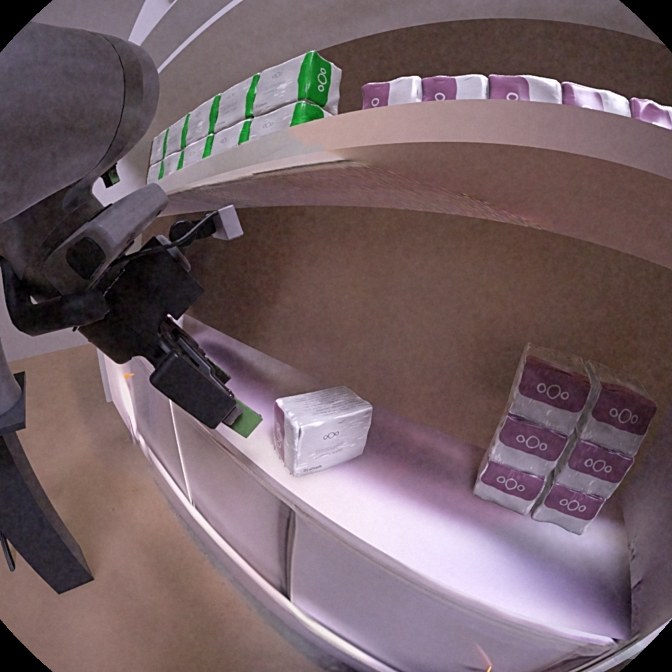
<question>Which is further into the scene, the point at (115, 252) or the white pack seen at (322, 86)?
1) the point at (115, 252)
2) the white pack seen at (322, 86)</question>
<answer>2</answer>
<question>which is deeper the point at (187, 344) or the point at (485, 478)
1) the point at (485, 478)
2) the point at (187, 344)</question>
<answer>1</answer>
<question>How far does the point at (618, 408) lie from the point of view of this shot?
1) 0.188 m
2) 0.372 m
3) 0.095 m
4) 0.048 m</question>
<answer>1</answer>
<question>How far does the point at (424, 79) lie from the point of view of this shot?
1) 0.104 m
2) 0.574 m
3) 0.184 m
4) 0.325 m</question>
<answer>3</answer>
<question>Compared with the point at (209, 385), is the point at (512, 399) farther from the camera?
1) No
2) Yes</question>
<answer>2</answer>
